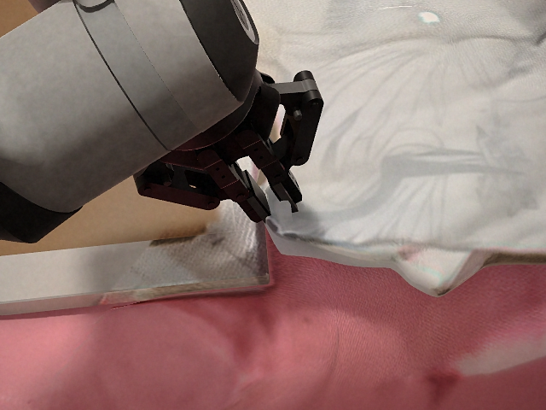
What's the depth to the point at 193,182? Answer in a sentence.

The camera is separated from the point at 193,182 by 1.3 m.

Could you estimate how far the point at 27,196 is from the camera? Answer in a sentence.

In this image, the depth of the point at 27,196 is roughly 1.1 m.

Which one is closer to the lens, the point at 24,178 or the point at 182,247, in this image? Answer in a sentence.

Depth-wise, of the point at 24,178 and the point at 182,247, the nearer is the point at 24,178.

